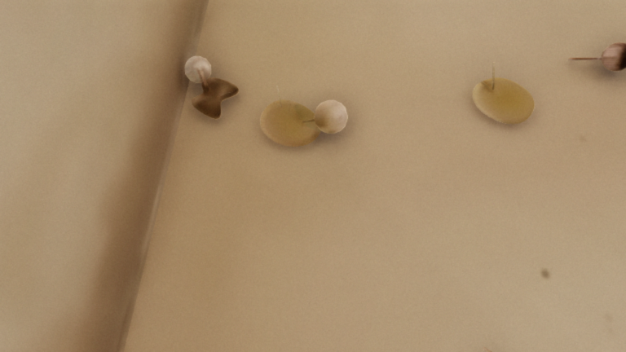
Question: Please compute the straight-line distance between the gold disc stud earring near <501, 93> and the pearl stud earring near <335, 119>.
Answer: 5.1 cm

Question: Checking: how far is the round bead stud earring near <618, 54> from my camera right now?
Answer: 14.6 cm

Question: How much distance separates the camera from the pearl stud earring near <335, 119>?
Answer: 13.6 cm

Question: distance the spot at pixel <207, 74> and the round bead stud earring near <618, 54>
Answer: 12.0 cm

